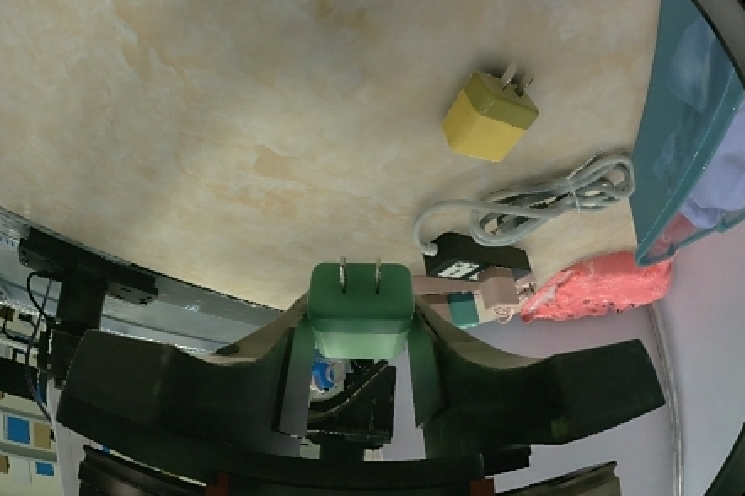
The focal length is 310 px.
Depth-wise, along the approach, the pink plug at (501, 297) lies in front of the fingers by 8.3 centimeters.
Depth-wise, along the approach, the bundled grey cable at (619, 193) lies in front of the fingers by 9.3 centimeters.
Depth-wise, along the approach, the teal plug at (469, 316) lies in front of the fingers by 11.3 centimeters.
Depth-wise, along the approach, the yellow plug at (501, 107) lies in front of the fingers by 6.5 centimeters.
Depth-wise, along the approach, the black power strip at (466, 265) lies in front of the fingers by 11.6 centimeters.
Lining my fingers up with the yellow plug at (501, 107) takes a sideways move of 7.3 centimeters to the right.
